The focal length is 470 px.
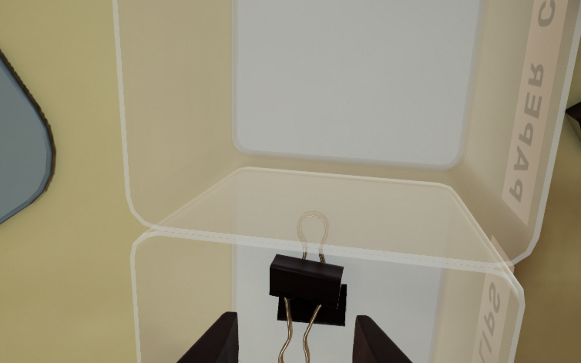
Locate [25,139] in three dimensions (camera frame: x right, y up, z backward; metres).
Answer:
(-0.083, 0.013, -0.146)

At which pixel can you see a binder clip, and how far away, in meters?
(311, 285), 0.131 meters

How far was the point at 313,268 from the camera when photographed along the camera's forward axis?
0.431 feet

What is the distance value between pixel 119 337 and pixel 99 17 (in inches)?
4.19

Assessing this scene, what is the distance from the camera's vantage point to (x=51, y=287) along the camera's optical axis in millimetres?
164

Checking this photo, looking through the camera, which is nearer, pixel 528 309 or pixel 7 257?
pixel 528 309

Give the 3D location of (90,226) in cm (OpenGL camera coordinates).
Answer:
(-6.6, -1.5, -15.4)

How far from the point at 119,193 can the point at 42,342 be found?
7.0 cm

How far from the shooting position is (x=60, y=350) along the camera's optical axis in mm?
171

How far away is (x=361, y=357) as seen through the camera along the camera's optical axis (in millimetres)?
100

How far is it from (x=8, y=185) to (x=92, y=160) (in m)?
0.031

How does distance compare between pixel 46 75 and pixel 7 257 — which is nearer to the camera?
pixel 46 75

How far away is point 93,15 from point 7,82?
1.40 inches

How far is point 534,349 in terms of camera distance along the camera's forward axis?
0.137 metres

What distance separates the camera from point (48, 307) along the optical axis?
0.166 m

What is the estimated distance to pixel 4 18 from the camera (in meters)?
0.139

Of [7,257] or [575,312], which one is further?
[7,257]

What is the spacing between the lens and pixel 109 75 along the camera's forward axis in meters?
0.138
